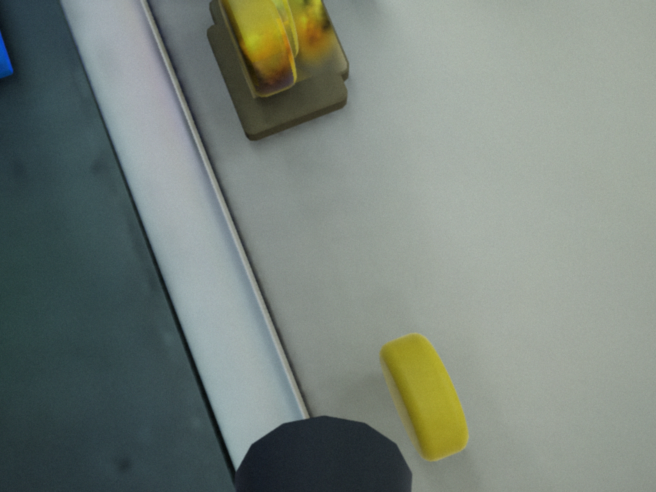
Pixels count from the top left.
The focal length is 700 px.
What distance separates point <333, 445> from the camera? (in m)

approximately 0.081 meters

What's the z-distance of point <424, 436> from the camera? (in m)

approximately 0.208 meters

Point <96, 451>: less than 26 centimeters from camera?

yes

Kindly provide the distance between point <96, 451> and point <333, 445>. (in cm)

approximately 12.1 centimeters

